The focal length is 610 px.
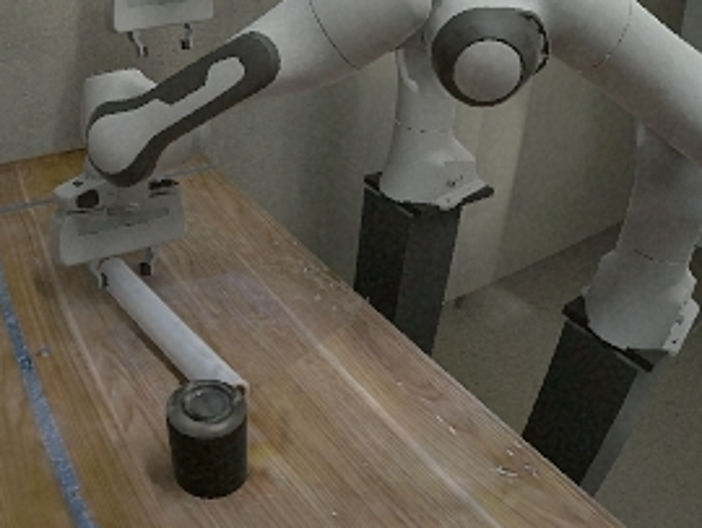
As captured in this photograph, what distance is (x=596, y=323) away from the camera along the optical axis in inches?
33.38

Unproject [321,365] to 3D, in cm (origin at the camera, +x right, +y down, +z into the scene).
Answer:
(-3.6, 12.8, 76.9)

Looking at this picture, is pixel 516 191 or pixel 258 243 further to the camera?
pixel 516 191

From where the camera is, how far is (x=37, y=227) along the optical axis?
0.961 metres

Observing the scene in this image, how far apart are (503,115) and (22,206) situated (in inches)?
62.78

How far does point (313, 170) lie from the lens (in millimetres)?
1672

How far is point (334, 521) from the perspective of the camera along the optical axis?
577 mm

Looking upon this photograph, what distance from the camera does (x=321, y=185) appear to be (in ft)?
5.632

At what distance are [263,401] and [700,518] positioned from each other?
1542mm

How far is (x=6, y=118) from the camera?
1.112m

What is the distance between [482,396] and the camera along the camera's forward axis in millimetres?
1962

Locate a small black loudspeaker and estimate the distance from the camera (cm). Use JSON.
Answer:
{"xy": [219, 459], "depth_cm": 54.8}

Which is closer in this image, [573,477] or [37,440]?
[37,440]

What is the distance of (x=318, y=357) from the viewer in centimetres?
78.1

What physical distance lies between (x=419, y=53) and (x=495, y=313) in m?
1.483

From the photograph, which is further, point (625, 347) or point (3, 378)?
point (625, 347)

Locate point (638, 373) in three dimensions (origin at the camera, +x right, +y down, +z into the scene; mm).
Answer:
(405, 163, 801)

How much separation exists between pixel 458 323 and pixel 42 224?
1634 millimetres
